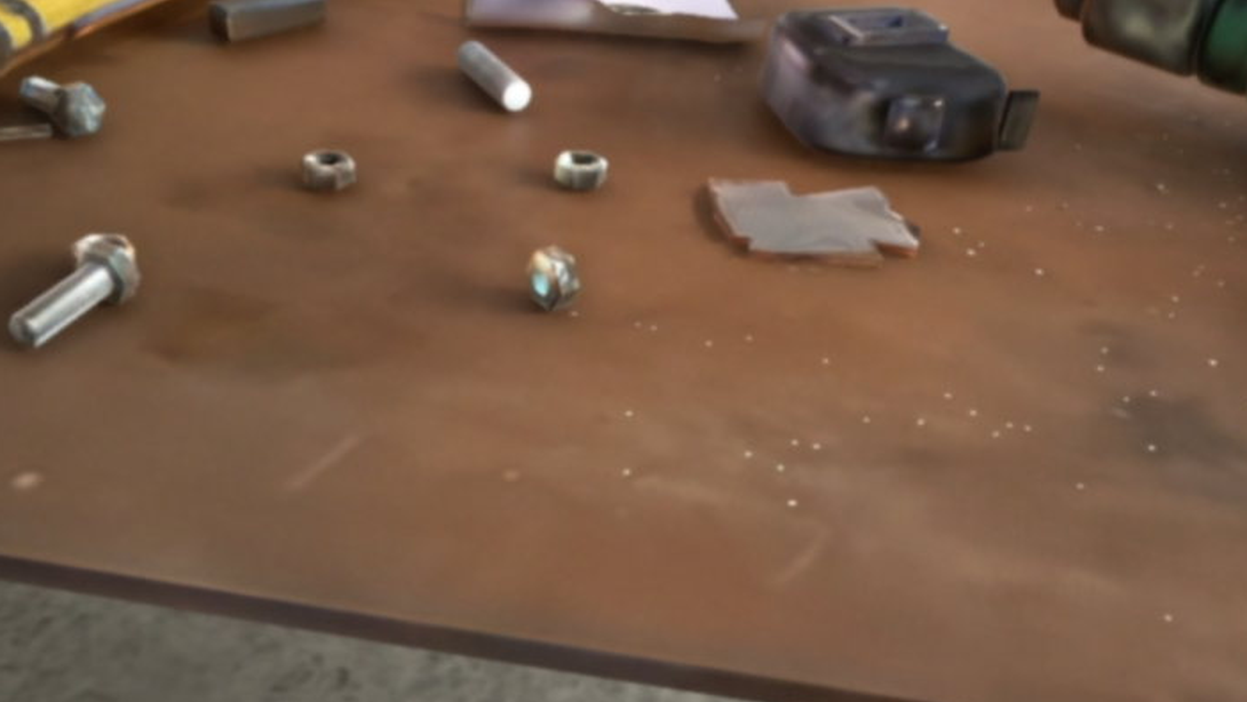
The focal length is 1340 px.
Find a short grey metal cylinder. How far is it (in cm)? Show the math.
Pixel: (265, 18)
Edges: (209, 24), (324, 1)
Apparent size = √((324 − 209)² + (24 − 1)²) = 117 px
Real size ≈ 4.2 cm
Distance = focal length × real size ÷ apparent size = 1340 × 4.2 ÷ 117 = 48.1 cm
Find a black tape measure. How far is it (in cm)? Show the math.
Pixel: (851, 70)
Edges: (758, 77), (1038, 92)
Apparent size = √((1038 − 758)² + (92 − 77)²) = 280 px
Real size ≈ 8.8 cm
Distance = focal length × real size ÷ apparent size = 1340 × 8.8 ÷ 280 = 42.1 cm
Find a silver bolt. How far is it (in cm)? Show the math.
Pixel: (98, 258)
Edges: (12, 335), (129, 257)
Apparent size = √((129 − 12)² + (335 − 257)²) = 141 px
Real size ≈ 3.2 cm
Distance = focal length × real size ÷ apparent size = 1340 × 3.2 ÷ 141 = 30.4 cm
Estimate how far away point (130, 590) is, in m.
0.24
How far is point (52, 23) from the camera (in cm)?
41.7
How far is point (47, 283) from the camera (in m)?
0.32
